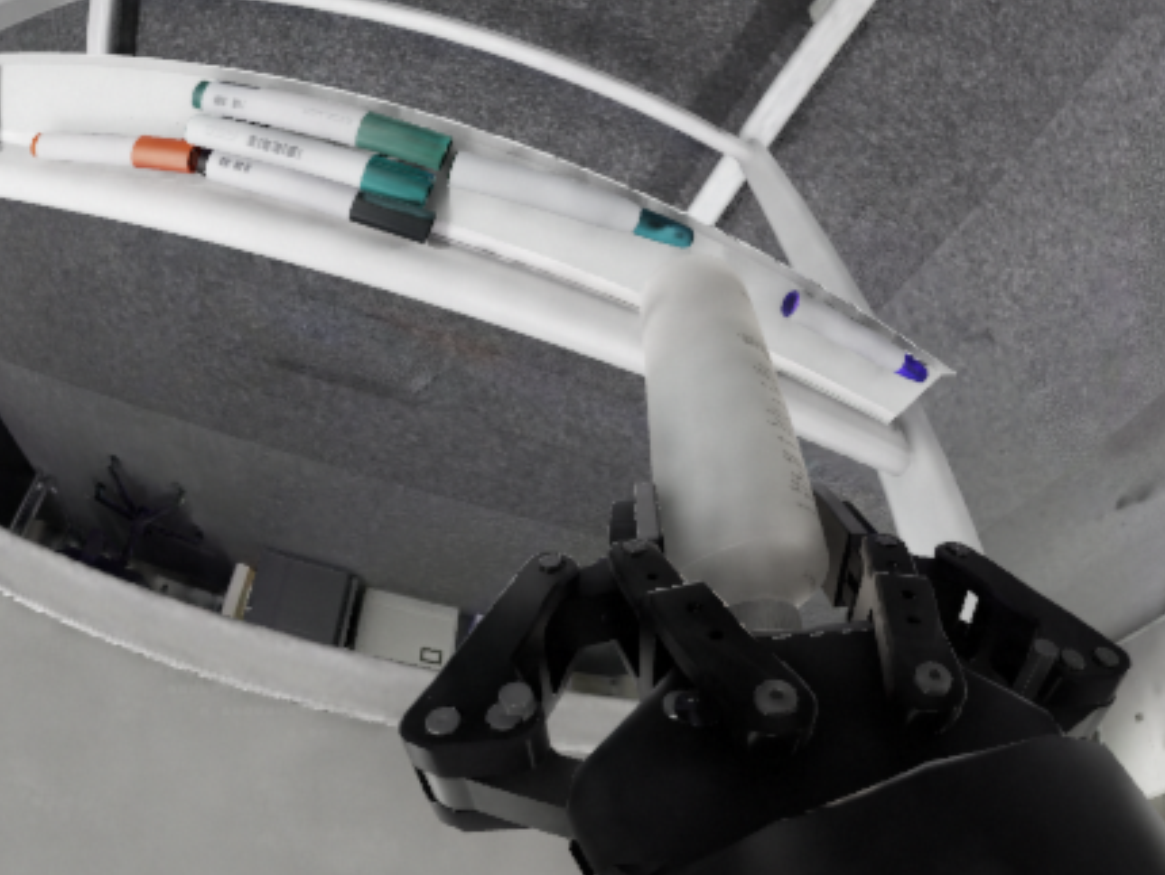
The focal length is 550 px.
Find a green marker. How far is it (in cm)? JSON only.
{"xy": [348, 120], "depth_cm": 19.0}
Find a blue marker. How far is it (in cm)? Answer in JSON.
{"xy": [795, 310], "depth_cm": 28.1}
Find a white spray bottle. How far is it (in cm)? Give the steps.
Position in the image: (705, 323)
Opposite edges: (650, 456), (790, 418)
Apparent span = √((790 − 650)² + (456 − 418)²) = 145 px
Real span ≈ 4.5 cm
Distance = focal length × real span ÷ apparent span = 550 × 4.5 ÷ 145 = 17.1 cm
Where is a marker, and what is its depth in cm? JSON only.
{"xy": [537, 193], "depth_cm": 22.7}
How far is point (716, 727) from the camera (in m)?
0.075
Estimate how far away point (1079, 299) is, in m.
1.098
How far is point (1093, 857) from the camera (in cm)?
2.4
